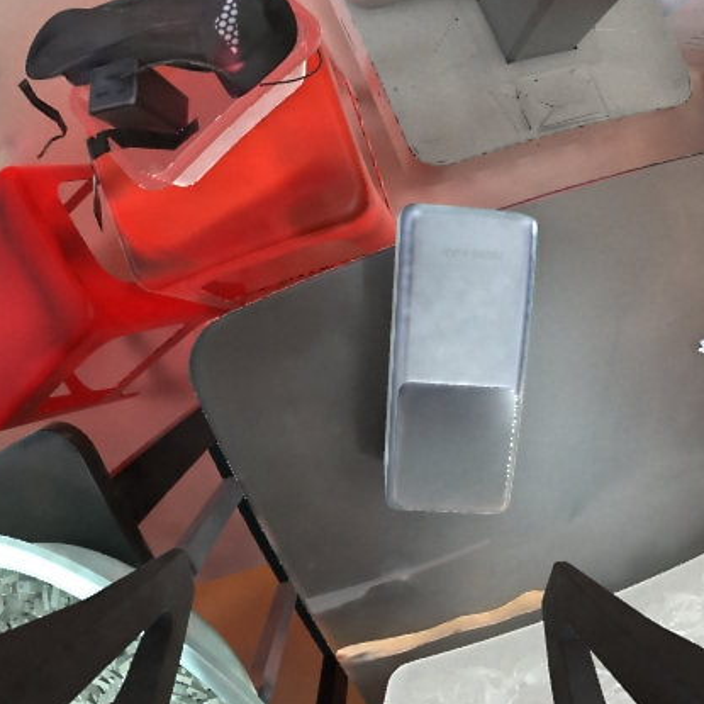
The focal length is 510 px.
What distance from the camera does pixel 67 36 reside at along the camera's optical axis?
36.1cm

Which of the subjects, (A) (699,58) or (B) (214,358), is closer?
(B) (214,358)

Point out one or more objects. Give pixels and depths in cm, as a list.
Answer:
- red plastic stool [265,173]: 52.3 cm

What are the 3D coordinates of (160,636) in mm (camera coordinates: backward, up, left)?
(-92, -59, 42)

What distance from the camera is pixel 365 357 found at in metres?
0.252

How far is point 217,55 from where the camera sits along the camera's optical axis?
0.395m

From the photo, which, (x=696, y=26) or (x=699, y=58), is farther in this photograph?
(x=699, y=58)

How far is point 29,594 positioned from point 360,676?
0.215 meters

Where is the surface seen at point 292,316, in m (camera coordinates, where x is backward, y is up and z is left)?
(-0.251, 0.018, 0.029)

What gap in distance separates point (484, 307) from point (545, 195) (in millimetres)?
83

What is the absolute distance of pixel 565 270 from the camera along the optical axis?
23.7 centimetres

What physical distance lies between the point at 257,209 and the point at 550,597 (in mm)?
500

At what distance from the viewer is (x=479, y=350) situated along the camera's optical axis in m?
0.197

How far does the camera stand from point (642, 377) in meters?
0.242

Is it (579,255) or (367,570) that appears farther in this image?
(367,570)

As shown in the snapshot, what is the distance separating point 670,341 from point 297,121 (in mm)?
429

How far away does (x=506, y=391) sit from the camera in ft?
0.648

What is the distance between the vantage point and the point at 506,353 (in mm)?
196
